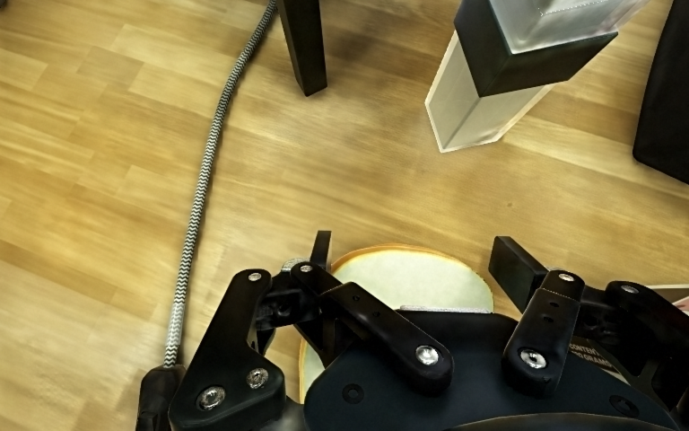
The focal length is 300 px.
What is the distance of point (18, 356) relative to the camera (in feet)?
0.625

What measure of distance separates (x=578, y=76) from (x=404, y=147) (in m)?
0.147

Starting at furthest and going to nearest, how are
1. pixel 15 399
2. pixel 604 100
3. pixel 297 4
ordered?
1. pixel 604 100
2. pixel 15 399
3. pixel 297 4

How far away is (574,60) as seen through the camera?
132 millimetres

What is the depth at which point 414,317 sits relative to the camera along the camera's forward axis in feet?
0.307

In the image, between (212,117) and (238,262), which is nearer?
(238,262)

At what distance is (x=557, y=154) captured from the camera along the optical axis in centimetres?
21.4

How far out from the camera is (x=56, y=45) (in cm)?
24.2

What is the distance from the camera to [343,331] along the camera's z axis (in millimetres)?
97

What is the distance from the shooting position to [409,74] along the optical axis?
23.0 cm

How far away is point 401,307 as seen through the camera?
0.326ft

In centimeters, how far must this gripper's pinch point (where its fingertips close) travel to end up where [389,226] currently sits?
3.4

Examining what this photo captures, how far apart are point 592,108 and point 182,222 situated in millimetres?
311

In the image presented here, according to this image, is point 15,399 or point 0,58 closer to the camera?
point 15,399

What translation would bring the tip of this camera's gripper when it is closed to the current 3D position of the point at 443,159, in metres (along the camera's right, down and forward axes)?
(0.035, -0.054, 0.043)

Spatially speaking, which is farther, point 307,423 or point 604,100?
point 604,100

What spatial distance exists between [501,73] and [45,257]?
29.9 cm

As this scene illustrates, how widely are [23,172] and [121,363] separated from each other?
0.159 metres

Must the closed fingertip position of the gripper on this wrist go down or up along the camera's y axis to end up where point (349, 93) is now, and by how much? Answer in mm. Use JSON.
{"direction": "up", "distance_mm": 107}

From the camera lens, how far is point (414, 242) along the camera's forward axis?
7.96 inches

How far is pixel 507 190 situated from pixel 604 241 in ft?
0.232

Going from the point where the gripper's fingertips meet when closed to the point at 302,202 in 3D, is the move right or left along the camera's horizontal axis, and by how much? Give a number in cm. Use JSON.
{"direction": "left", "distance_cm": 6.6}

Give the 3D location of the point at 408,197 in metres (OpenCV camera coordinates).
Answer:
(0.045, -0.013, 0.209)

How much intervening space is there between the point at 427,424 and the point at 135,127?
0.863 feet

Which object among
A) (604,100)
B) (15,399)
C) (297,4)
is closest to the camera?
(297,4)

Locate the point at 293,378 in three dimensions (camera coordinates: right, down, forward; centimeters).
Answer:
(-3.2, 10.2, 18.5)

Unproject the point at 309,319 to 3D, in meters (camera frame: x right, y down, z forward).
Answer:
(-0.014, 0.042, 0.119)
